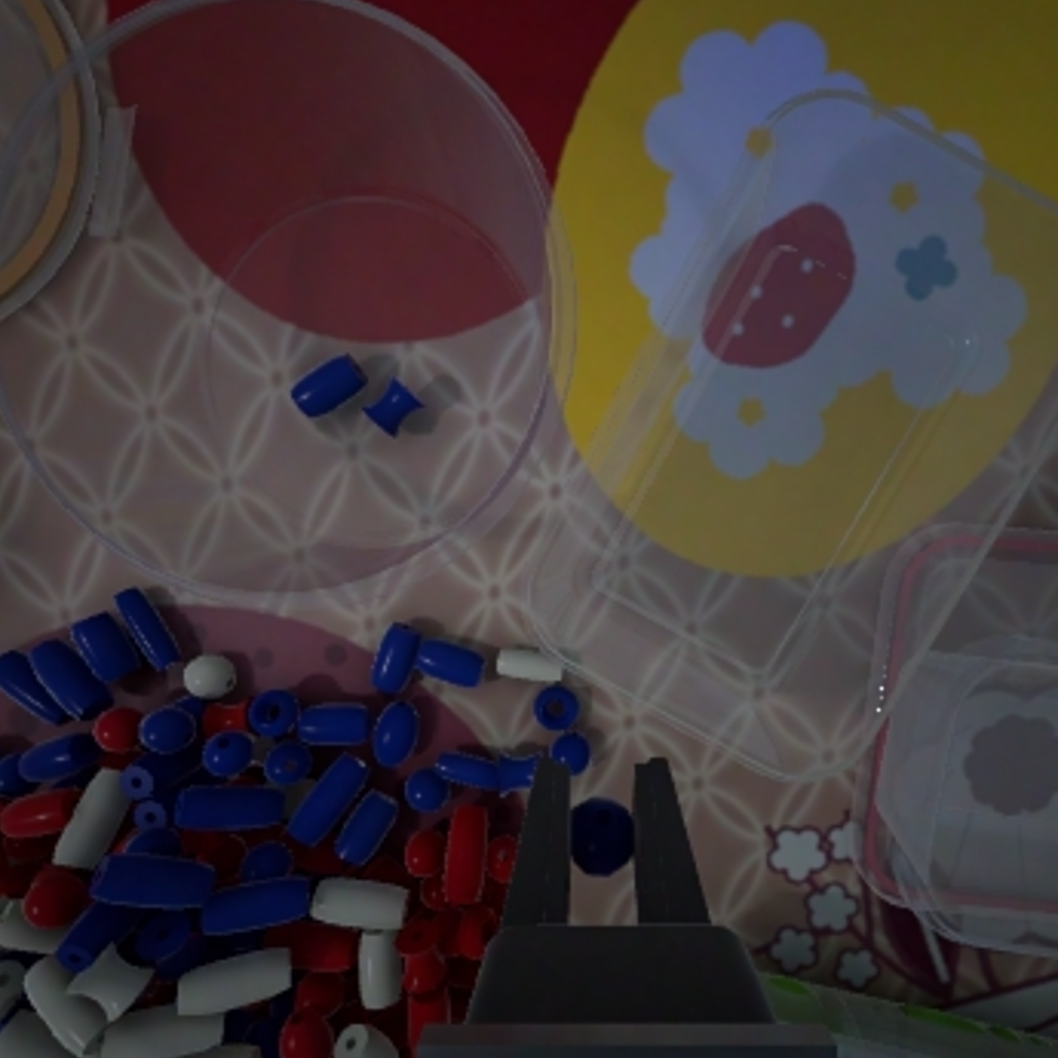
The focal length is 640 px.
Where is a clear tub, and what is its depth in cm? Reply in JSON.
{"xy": [814, 461], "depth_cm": 22.6}
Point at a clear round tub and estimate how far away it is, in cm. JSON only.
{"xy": [243, 133], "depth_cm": 19.4}
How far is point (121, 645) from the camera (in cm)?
23.1
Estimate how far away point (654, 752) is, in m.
0.24
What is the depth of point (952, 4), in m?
0.22
